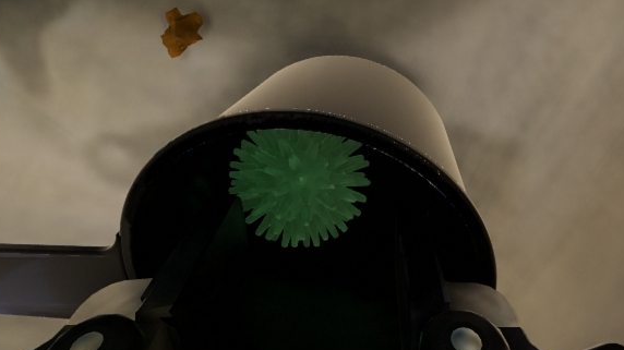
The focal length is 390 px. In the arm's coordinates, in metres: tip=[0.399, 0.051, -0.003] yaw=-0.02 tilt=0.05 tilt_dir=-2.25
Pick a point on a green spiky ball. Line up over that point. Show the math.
Green spiky ball: pixel (302, 159)
Going straight down, the gripper lands at: (321, 215)
Error right in the image ≈ -0.004 m
Error up in the image ≈ 0.013 m
Image right, in the arm's axes = (cos(yaw), sin(yaw)) = (cos(-0.02), sin(-0.02)) = (1.000, -0.020)
Image up, in the arm's axes = (-sin(yaw), cos(yaw)) = (0.020, 1.000)
Move = error right × image right + error up × image up = -0.004 × (1.000, -0.020) + 0.013 × (0.020, 1.000) = (-0.004, 0.013) m
Target = tip + move = (0.399, 0.051) + (-0.004, 0.013) = (0.395, 0.064) m
Distance to move = √((-0.004)² + 0.013²) = 0.014 m
Already lined up (within 0.02 m)? 0.014 < 0.02, so yes
